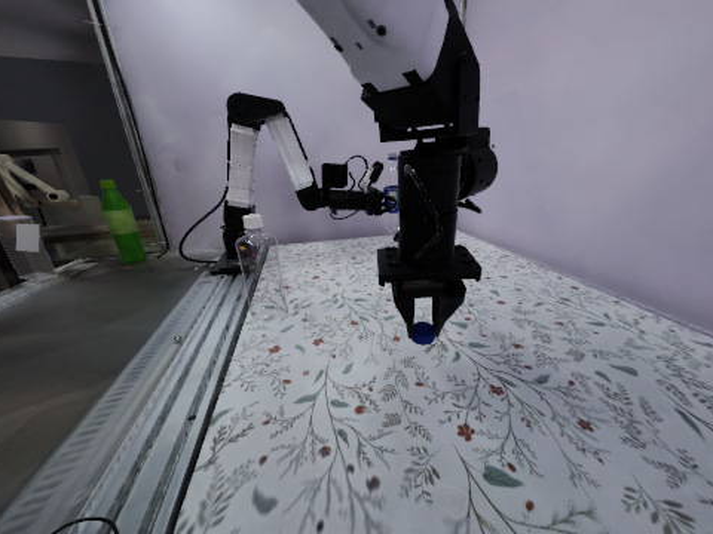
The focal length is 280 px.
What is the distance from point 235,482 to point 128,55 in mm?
1070

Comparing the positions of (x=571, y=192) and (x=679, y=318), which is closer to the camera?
(x=679, y=318)

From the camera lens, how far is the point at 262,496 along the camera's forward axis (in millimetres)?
254

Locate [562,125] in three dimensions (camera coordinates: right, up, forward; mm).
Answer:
(497, 337, 610)

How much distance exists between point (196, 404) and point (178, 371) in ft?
0.24

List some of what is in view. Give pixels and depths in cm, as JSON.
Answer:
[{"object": "clear bottle", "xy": [260, 279], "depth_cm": 50.7}, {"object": "green bottle", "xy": [124, 239], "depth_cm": 90.2}]

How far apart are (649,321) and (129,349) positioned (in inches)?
32.96

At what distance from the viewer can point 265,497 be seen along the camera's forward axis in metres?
0.25

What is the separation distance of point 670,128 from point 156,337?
3.019 ft

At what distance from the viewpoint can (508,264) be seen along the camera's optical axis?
710 mm

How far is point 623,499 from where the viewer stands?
0.20 metres

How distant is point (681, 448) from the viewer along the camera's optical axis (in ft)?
0.75

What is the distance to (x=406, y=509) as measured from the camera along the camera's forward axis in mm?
225

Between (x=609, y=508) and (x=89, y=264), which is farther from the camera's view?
(x=89, y=264)

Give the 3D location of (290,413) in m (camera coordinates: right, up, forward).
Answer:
(-0.067, -0.164, 0.334)

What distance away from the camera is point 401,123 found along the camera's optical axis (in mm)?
243

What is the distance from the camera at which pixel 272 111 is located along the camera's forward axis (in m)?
0.71

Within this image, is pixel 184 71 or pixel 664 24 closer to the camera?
pixel 664 24
